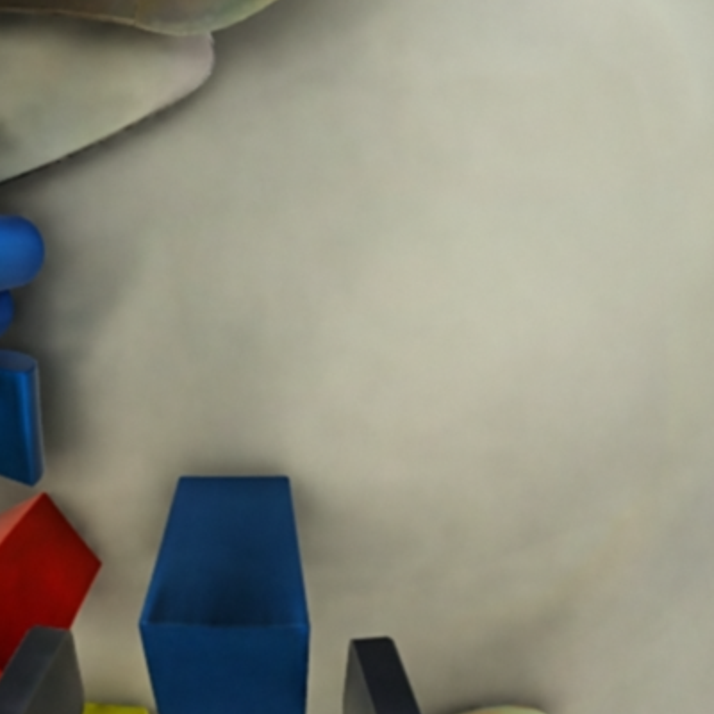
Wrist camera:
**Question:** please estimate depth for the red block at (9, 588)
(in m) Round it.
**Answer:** That's 0.10 m.

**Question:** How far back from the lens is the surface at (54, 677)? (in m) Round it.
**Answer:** It's 0.07 m away.

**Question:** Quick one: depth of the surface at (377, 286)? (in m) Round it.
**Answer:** The surface at (377, 286) sits about 0.13 m away.

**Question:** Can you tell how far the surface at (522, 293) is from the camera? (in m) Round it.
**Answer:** 0.14 m, roughly.

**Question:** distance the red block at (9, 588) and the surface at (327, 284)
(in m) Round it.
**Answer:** Roughly 0.11 m.

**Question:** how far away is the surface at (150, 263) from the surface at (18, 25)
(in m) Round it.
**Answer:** Straight line: 0.08 m.

